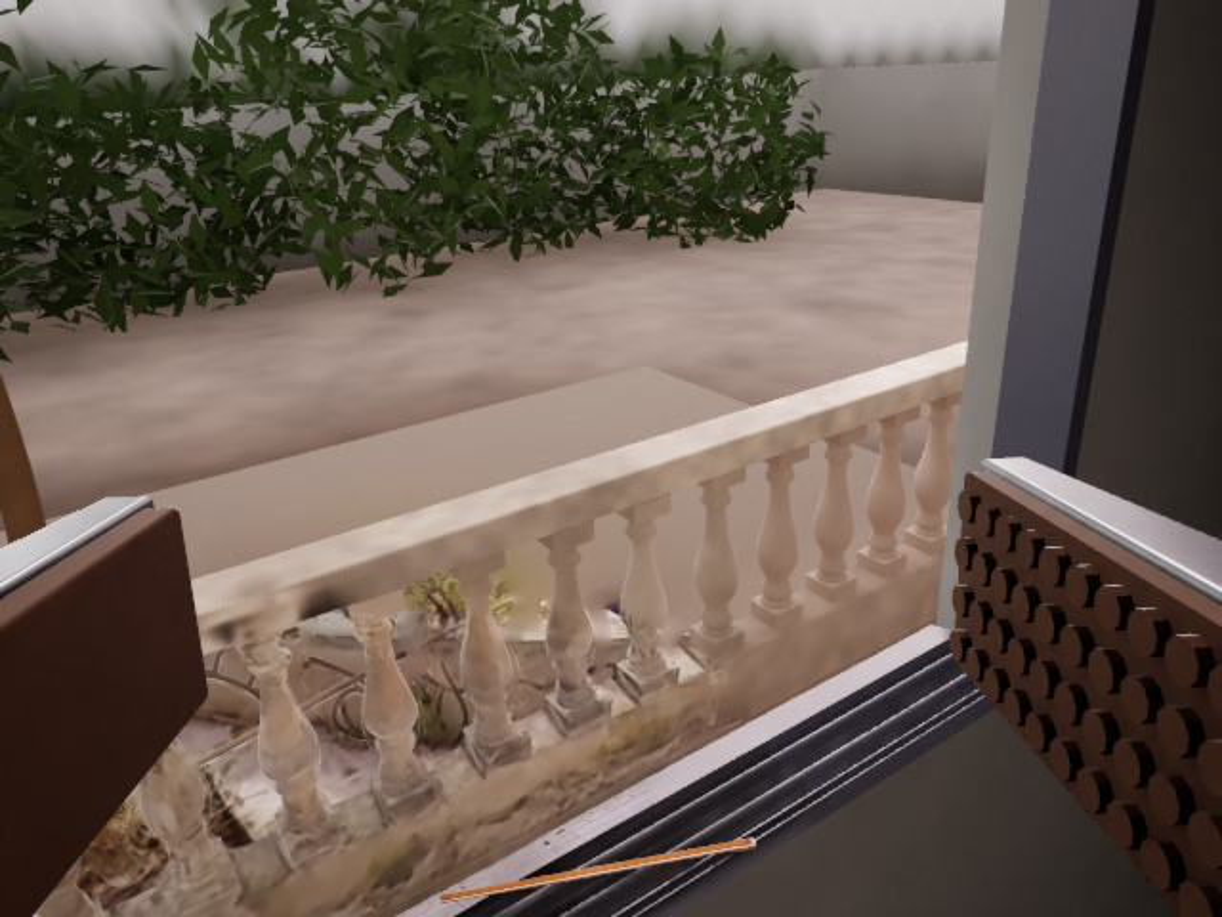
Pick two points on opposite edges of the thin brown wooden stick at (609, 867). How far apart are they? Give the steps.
Actual size ~ 26.1 cm
Edges: (441, 897), (755, 842)
Apparent size = sqrt((755 - 441)**2 + (897 - 842)**2) = 319 px
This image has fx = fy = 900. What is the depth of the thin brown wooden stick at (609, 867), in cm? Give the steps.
Distance from the camera = focal length * actual size / apparent size = 900 * 26.1 / 319 = 73.6 cm
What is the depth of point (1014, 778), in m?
1.02
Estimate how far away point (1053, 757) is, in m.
0.07
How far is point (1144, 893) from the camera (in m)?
1.44
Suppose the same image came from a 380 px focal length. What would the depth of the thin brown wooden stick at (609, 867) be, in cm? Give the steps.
Distance from the camera = focal length * actual size / apparent size = 380 * 26.1 / 319 = 31.1 cm
